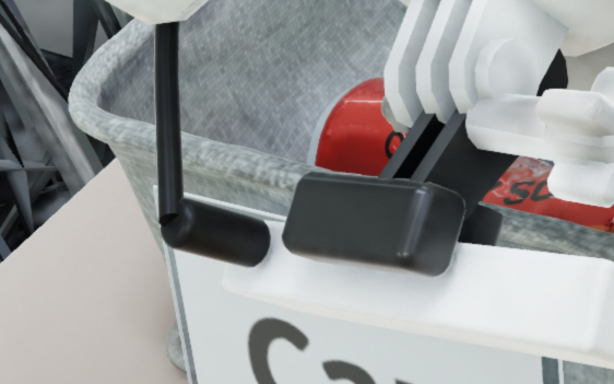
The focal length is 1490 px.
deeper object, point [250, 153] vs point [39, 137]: point [39, 137]
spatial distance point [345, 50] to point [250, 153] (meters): 0.152
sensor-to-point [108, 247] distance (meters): 0.508
